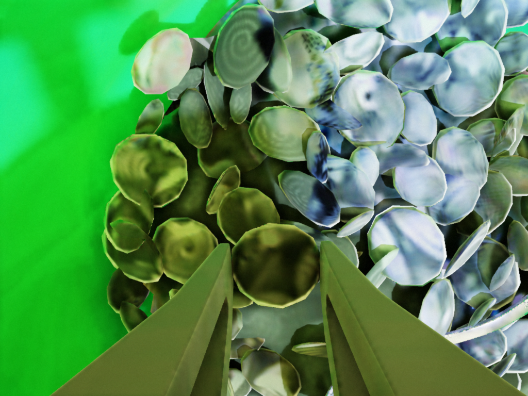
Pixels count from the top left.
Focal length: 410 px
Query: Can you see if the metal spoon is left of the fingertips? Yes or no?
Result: no
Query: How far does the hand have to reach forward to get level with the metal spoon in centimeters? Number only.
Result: 1.1
